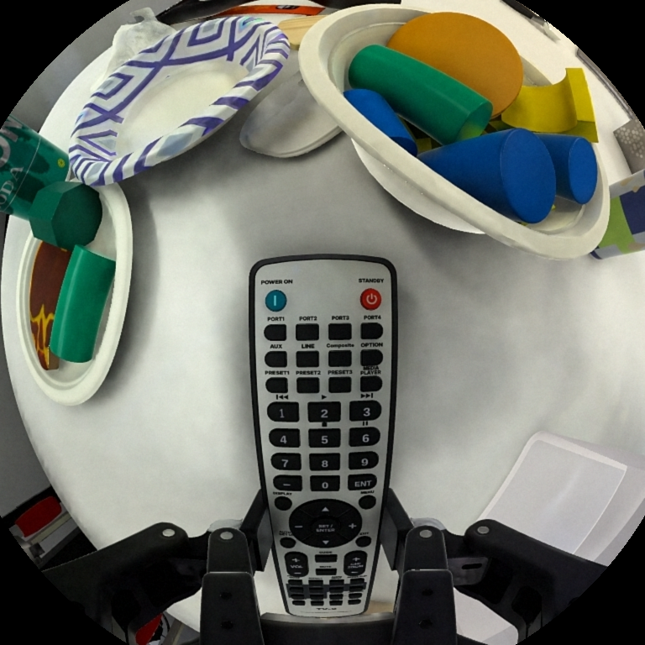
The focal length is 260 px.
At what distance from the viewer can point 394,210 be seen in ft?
0.380

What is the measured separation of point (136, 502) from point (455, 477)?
20.8 cm

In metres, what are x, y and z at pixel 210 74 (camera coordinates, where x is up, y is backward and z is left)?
(0.177, -0.111, 0.080)

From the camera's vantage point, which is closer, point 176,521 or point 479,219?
point 479,219

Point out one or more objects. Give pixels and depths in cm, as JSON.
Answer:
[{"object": "dark green block", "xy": [62, 205], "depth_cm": 7.7}, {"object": "remote", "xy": [302, 436], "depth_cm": 8.3}, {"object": "white bowl", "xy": [584, 226], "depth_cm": 5.9}]

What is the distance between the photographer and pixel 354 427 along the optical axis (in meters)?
0.083

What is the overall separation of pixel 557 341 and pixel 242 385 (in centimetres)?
18.8

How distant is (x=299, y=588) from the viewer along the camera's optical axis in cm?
8.3

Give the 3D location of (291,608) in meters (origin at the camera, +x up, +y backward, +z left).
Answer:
(-0.168, -0.084, 0.018)

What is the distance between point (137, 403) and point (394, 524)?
5.51 inches

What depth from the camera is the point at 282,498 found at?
0.082 m

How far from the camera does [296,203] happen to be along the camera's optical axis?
11.5cm

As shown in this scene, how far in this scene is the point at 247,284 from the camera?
11.6 cm

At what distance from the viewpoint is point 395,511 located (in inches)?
3.04

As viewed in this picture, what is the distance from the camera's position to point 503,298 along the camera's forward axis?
0.381 feet

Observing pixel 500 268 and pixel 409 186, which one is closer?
pixel 409 186

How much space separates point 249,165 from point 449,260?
11.4 centimetres

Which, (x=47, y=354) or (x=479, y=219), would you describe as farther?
(x=47, y=354)
